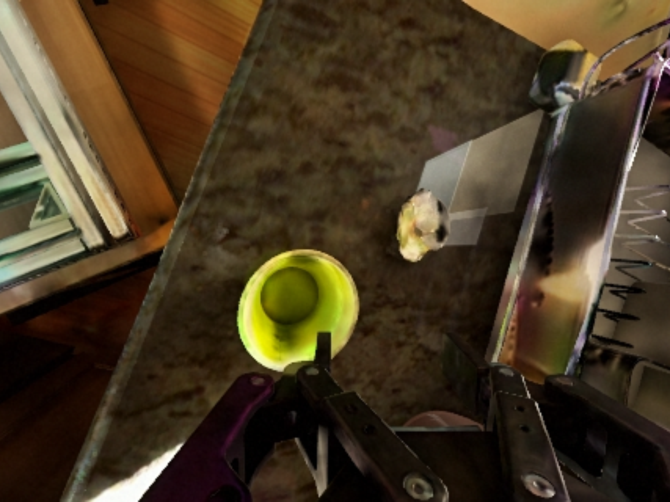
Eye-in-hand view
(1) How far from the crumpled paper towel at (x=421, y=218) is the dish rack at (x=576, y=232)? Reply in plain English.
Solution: Approximately 0.138 meters.
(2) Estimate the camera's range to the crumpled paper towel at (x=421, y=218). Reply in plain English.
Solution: That's 0.277 meters.
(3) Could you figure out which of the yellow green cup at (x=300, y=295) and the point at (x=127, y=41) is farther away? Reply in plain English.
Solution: The point at (x=127, y=41) lies farther out.
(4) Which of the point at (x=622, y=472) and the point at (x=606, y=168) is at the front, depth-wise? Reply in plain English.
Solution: The point at (x=622, y=472) sits closer.
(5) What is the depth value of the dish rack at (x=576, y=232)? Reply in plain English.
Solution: 0.268 meters from the camera.
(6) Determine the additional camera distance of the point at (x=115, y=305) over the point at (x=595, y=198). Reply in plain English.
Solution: Close to 0.793 meters.
